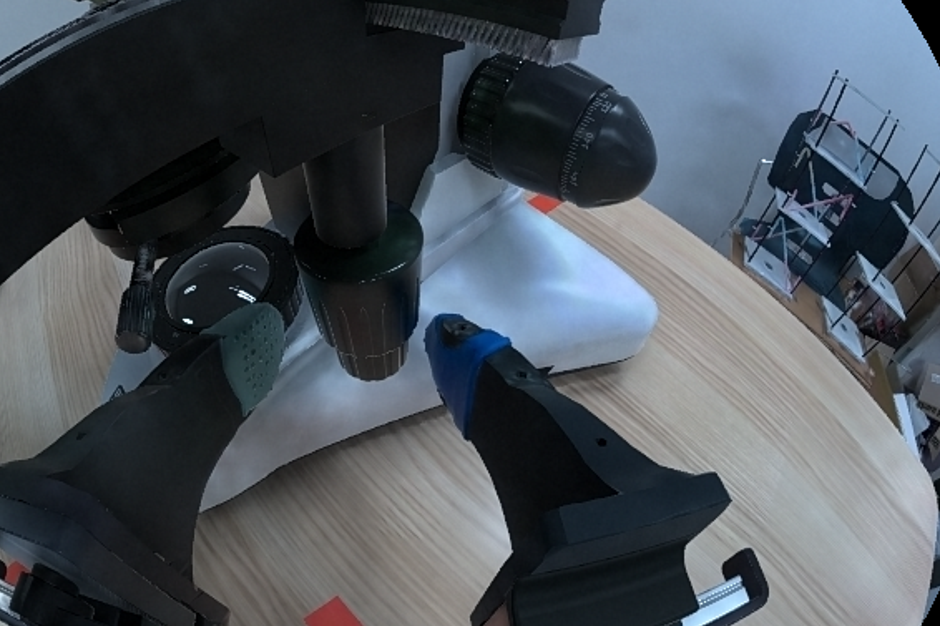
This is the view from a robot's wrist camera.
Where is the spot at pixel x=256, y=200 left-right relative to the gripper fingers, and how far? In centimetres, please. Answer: 9.8 cm left
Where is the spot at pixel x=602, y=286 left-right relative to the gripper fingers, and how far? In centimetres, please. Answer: 12.1 cm right
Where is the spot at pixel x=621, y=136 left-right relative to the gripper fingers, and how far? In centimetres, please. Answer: 8.7 cm right
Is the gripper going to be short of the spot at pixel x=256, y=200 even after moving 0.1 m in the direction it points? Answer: yes
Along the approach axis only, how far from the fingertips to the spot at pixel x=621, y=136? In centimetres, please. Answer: 2.1 cm
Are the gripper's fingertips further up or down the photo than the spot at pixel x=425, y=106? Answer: down
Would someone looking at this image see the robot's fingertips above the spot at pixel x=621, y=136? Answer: no
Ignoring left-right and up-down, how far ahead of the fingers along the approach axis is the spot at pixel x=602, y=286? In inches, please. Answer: 2.5 in
